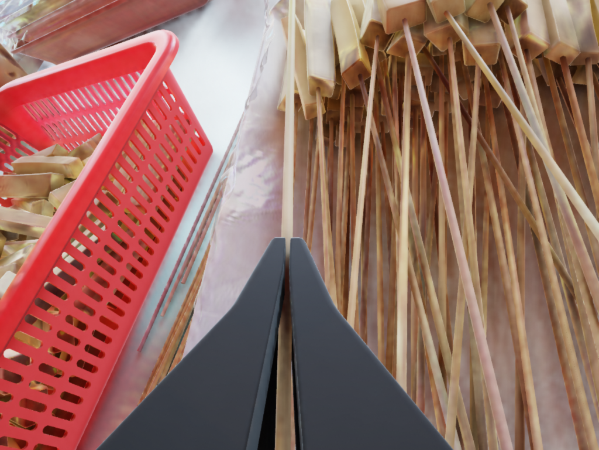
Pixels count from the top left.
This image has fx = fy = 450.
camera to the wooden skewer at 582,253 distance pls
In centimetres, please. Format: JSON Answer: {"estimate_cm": 13.7}
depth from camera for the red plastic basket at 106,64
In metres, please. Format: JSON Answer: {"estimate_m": 0.382}
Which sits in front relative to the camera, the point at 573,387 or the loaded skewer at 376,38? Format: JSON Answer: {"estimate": "point at 573,387"}
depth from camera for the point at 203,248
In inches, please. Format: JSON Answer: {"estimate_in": 13.7}
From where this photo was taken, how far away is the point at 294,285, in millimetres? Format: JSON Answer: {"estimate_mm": 88}
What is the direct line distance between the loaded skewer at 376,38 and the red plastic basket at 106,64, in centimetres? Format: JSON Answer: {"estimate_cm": 24.2}
